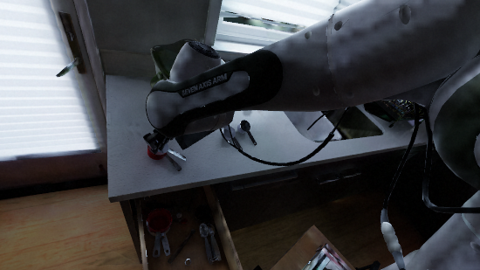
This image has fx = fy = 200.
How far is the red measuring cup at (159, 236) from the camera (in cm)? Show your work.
Real span ≈ 15.4 cm
Opposite edges: (159, 209), (159, 255)
Span in pixels = 255 - 209 = 46 px
Depth = focal length · real span / span in pixels = 200 · 15.4 / 46 = 67.0 cm
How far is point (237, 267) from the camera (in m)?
0.60
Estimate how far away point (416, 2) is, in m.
0.17
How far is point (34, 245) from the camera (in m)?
1.18
